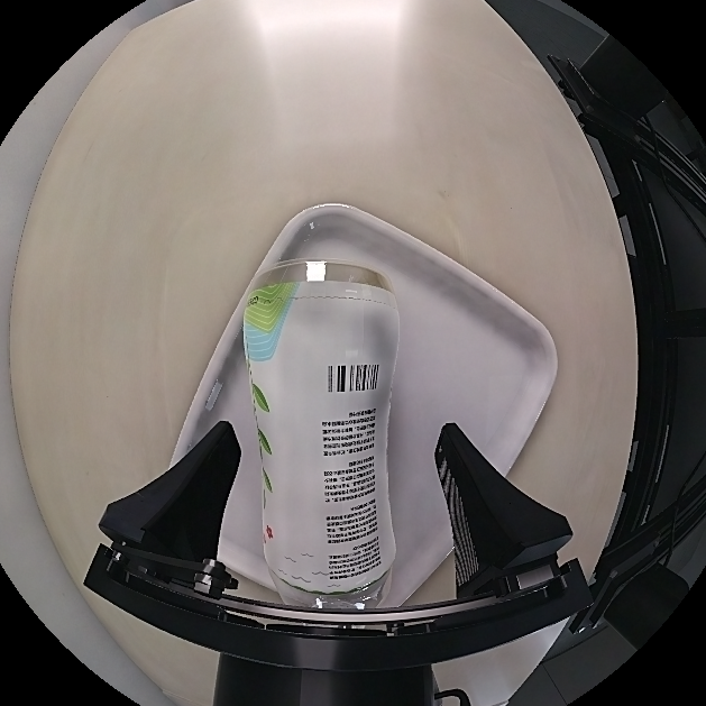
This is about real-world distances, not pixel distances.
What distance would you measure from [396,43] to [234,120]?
193mm

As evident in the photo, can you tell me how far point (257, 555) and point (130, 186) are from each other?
319 mm

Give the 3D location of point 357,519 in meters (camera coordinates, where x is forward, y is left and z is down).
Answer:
(0.099, -0.002, 0.066)

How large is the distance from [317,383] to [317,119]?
0.201 meters

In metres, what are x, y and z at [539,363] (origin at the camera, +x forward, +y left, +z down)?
(0.158, -0.122, 0.006)

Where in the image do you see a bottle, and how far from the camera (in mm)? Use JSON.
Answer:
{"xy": [313, 369], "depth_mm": 94}

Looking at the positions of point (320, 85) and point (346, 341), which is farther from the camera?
point (320, 85)

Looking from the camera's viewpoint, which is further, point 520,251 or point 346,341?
point 520,251

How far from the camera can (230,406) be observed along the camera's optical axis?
16.1 centimetres

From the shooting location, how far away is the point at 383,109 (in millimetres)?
164

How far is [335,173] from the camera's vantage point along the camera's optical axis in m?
0.164

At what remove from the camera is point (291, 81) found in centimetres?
16.3

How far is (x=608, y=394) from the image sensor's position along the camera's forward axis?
16.5 centimetres

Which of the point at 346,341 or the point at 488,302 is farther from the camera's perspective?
the point at 488,302

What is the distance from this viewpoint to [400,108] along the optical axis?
16.4 cm

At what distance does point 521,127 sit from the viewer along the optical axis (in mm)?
164

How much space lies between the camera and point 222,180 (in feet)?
0.537

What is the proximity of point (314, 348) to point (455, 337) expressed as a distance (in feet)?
0.330
